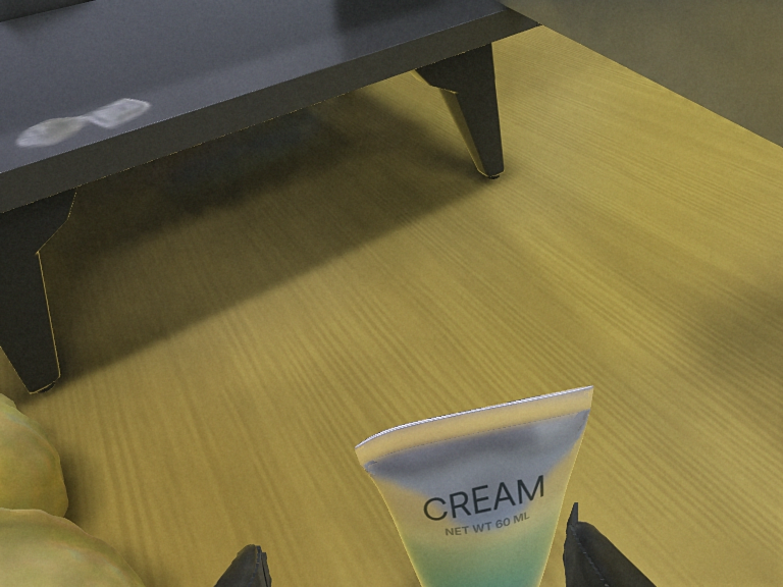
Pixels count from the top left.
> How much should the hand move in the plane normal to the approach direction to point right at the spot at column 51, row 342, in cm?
left by 19 centimeters, down by 6 centimeters
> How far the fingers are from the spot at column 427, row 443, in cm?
3 centimeters
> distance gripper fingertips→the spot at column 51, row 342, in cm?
27 centimeters
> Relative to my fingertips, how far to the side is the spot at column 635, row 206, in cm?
right by 18 centimeters
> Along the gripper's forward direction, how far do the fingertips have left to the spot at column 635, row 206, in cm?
29 centimeters
